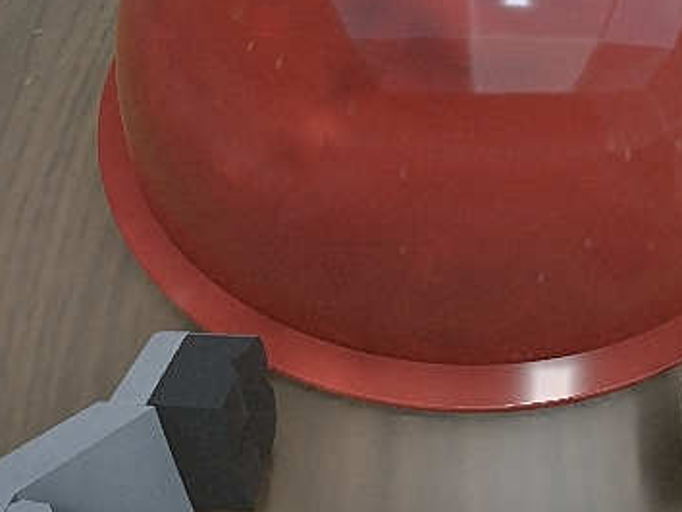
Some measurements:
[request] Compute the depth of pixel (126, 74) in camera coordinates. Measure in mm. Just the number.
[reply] 94
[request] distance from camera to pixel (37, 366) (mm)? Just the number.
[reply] 105
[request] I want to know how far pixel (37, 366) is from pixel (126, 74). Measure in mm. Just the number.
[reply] 55
